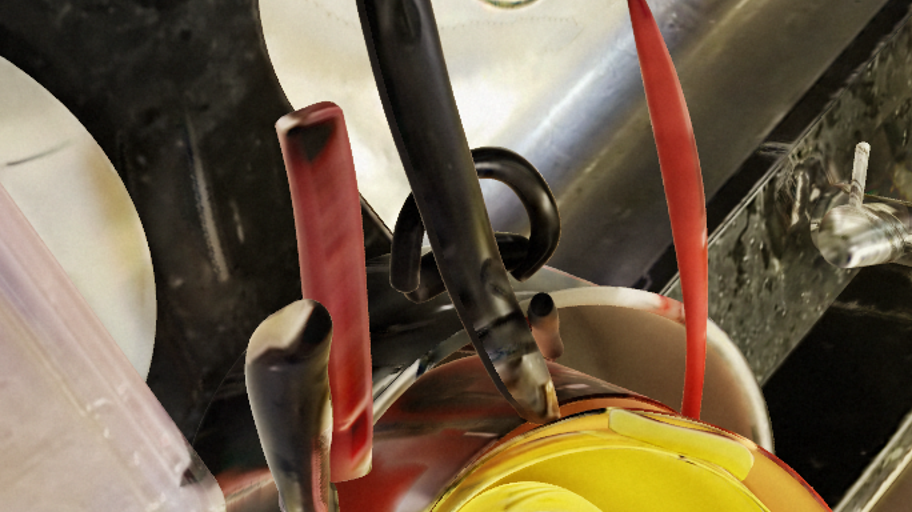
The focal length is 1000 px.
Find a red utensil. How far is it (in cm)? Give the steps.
Pixel: (691, 250)
Endpoints: (655, 20), (702, 382)
Size in pixels = sqrt((702 - 655)^2 + (382 - 20)^2) = 365 px
Actual size: about 14.5 cm
Distance from the camera = focal length * actual size / size in pixels = 1000 * 14.5 / 365 = 39.7 cm
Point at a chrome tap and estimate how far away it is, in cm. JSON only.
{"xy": [886, 242], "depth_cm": 55.4}
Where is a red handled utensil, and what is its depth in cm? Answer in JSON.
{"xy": [323, 124], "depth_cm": 26.2}
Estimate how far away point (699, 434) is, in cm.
35.3
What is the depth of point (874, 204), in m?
0.564
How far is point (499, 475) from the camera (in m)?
0.346
